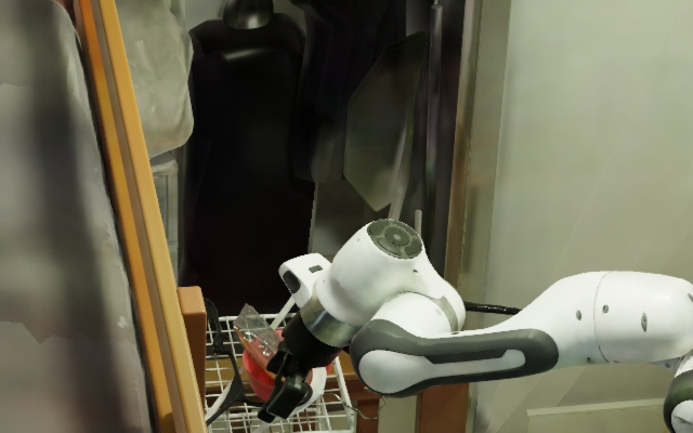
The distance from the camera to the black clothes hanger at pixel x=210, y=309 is 3.7 m.
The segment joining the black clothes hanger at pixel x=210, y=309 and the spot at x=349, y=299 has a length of 0.5 m.
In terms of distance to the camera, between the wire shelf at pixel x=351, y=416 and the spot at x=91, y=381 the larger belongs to the wire shelf at pixel x=351, y=416.
